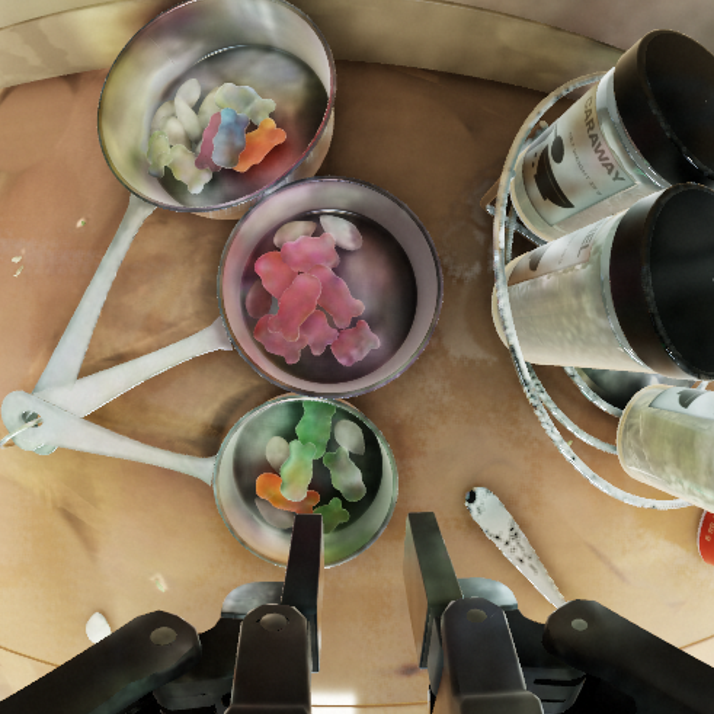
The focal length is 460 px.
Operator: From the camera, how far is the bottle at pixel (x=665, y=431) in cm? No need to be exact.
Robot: 14
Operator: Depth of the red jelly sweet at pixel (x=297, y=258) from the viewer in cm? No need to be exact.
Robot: 17
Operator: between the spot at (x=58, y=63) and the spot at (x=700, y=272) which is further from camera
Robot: spot at (x=58, y=63)
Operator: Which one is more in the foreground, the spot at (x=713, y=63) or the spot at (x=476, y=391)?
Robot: spot at (x=713, y=63)
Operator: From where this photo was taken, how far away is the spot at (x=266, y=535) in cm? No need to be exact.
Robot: 16
